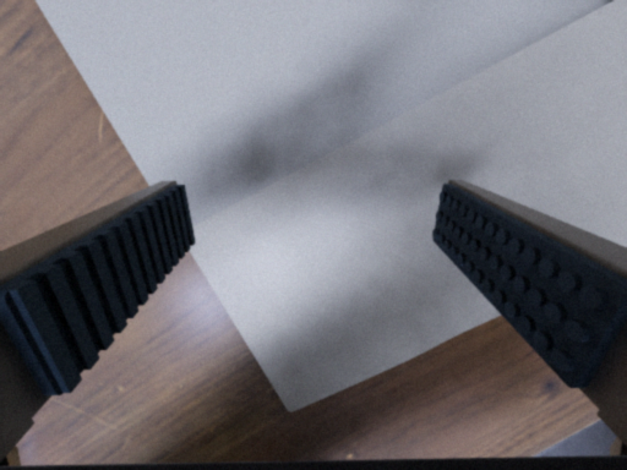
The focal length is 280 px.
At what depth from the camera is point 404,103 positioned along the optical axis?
12.9 centimetres

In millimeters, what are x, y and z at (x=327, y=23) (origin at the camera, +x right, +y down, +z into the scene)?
(6, -91, 122)

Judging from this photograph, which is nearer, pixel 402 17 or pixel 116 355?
pixel 402 17

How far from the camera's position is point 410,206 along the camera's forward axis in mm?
139

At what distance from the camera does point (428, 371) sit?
0.519 ft

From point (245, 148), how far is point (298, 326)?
93 mm

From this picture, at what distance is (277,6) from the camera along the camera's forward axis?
4.78 inches

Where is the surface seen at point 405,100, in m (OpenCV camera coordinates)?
(0.042, -0.061, 0.128)

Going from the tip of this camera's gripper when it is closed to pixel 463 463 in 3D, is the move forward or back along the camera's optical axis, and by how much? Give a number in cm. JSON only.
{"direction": "back", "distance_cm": 8.3}

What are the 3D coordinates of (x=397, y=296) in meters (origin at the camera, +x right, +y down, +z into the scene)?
(0.043, 0.032, 0.147)

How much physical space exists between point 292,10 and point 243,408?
0.201m

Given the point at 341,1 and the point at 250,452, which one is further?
the point at 250,452

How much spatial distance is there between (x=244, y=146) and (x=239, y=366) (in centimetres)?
11.7

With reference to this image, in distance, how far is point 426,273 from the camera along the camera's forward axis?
146 millimetres

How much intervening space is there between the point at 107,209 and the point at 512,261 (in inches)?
3.31

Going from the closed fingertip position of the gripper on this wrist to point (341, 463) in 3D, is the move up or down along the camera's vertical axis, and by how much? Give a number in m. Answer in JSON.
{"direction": "down", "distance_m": 0.026}

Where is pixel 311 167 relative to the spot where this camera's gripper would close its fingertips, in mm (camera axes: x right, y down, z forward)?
(-1, -20, 35)

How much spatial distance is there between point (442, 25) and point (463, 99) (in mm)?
32

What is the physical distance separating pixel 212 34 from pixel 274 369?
16.6cm

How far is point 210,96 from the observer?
0.130 meters

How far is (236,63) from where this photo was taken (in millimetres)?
127

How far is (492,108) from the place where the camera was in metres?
0.128

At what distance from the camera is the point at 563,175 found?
135mm

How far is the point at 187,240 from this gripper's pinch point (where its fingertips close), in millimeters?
43

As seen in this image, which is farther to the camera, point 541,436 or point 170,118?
point 541,436
